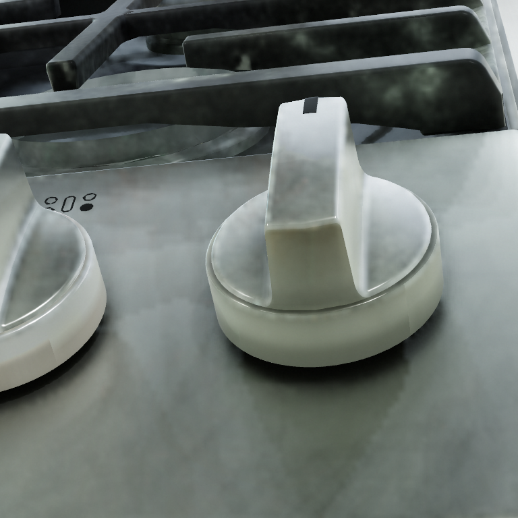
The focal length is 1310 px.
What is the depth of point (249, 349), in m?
0.278
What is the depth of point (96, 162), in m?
0.456
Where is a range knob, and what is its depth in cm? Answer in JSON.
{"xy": [329, 257], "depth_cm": 25.8}
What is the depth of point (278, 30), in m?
0.417
